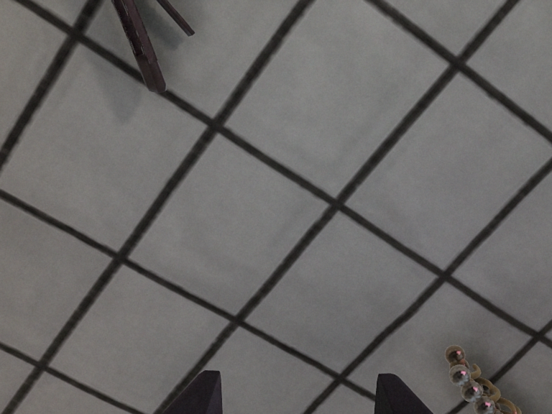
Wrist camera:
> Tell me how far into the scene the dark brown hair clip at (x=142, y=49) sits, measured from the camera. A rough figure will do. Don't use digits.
Fifteen centimetres
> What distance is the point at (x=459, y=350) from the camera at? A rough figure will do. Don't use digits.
Nineteen centimetres
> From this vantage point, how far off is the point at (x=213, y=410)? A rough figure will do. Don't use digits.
Ten centimetres
